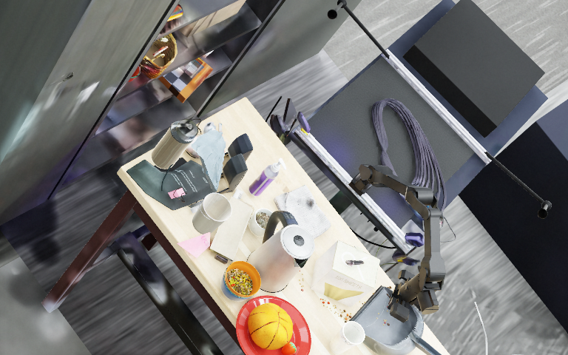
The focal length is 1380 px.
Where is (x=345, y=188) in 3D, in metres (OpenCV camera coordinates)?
(0.215, 0.040, 4.808)

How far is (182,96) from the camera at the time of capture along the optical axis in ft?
17.185

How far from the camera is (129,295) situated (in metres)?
5.311

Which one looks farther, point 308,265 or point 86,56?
point 308,265

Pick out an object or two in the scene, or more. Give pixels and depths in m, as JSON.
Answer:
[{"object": "white cardboard box", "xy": [340, 285], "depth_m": 4.421}, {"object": "silver electric kettle", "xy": [274, 274], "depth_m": 4.308}, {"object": "container", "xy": [205, 215], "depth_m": 4.294}]

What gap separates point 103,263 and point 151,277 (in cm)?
38.2

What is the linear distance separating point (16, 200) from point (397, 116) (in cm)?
143.3

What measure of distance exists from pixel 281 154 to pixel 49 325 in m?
1.142

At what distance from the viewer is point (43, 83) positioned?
418.3cm

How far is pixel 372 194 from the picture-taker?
15.832 ft

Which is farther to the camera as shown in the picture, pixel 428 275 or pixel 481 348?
pixel 481 348

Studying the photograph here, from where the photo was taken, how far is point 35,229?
527.1 cm

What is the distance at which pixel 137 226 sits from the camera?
17.960 ft

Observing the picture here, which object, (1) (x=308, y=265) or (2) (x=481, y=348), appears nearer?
(1) (x=308, y=265)

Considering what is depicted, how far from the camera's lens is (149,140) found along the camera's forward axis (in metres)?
5.636

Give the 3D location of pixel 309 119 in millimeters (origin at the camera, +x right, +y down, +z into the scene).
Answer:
(90, -205, 4861)

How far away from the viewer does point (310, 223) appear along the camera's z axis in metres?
4.560

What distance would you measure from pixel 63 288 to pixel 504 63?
1.887 meters
